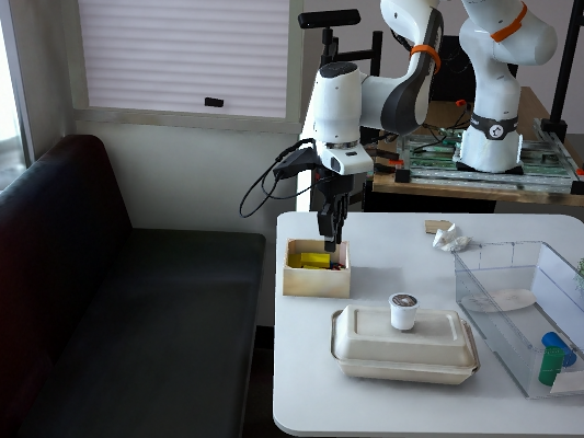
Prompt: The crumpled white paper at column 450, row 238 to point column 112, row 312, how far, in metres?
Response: 0.88

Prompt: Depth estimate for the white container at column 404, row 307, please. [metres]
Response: 1.01

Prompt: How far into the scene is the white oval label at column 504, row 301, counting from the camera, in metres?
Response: 1.23

